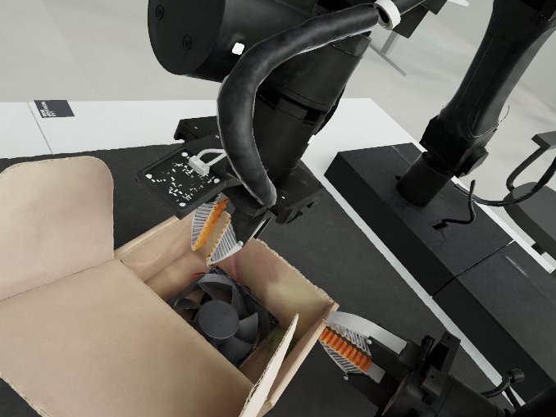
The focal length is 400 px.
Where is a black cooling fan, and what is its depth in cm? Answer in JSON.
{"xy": [225, 323], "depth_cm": 39.0}
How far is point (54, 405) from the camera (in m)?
0.202
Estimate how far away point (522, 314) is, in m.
0.565
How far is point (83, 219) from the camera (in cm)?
28.4
